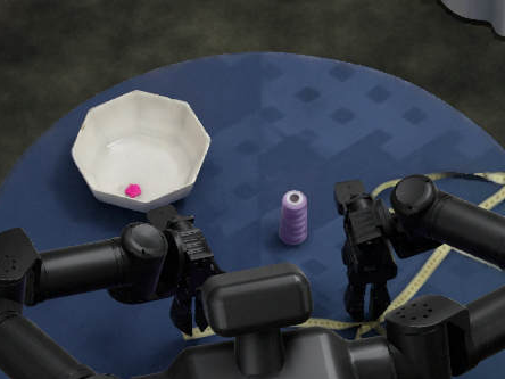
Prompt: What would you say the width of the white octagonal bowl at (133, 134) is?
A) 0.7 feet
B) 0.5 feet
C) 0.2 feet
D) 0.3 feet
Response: A

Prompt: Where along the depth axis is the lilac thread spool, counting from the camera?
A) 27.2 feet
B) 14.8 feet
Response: B

